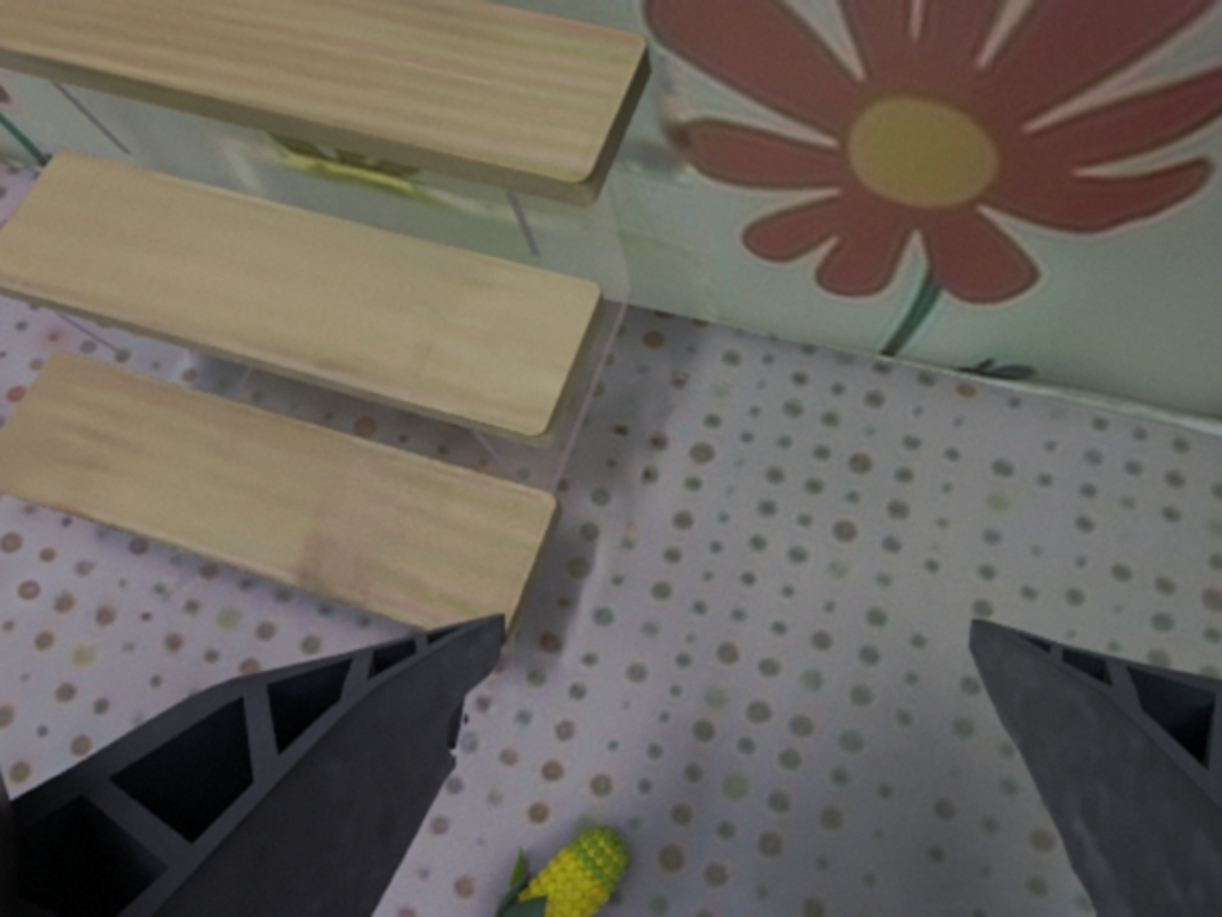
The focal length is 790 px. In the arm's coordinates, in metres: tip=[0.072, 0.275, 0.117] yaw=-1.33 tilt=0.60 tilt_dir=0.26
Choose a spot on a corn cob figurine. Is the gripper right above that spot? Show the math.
Corn cob figurine: pixel (575, 896)
Where the gripper would land: (741, 700)
Gap right in the image ~ -0.054 m
Gap up in the image ~ -0.063 m
Image right, in the arm's axes = (cos(yaw), sin(yaw)) = (cos(-1.33), sin(-1.33)) = (0.238, -0.971)
Image up, in the arm's axes = (-sin(yaw), cos(yaw)) = (0.971, 0.238)
Move = gap right * image right + gap up * image up = -0.054 * (0.238, -0.971) + (-0.063) * (0.971, 0.238) = (-0.074, 0.037) m
Goal = tip + move = (0.072, 0.275) + (-0.074, 0.037) = (-0.002, 0.312) m
Distance to move = sqrt((-0.074)**2 + 0.037**2) = 0.083 m
Lined up (within 0.02 m)? 0.083 >= 0.02, so no
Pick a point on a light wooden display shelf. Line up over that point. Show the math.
Light wooden display shelf: pixel (236, 226)
Where the gripper would land: (741, 700)
Gap right in the image ~ -0.165 m
Gap up in the image ~ 0.140 m
Image right, in the arm's axes = (cos(yaw), sin(yaw)) = (cos(-1.33), sin(-1.33)) = (0.238, -0.971)
Image up, in the arm's axes = (-sin(yaw), cos(yaw)) = (0.971, 0.238)
Move = gap right * image right + gap up * image up = -0.165 * (0.238, -0.971) + 0.140 * (0.971, 0.238) = (0.097, 0.194) m
Goal = tip + move = (0.072, 0.275) + (0.097, 0.194) = (0.169, 0.469) m
Distance to move = sqrt(0.097**2 + 0.194**2) = 0.217 m
Lined up to begin with (within 0.02 m)? 0.217 >= 0.02, so no
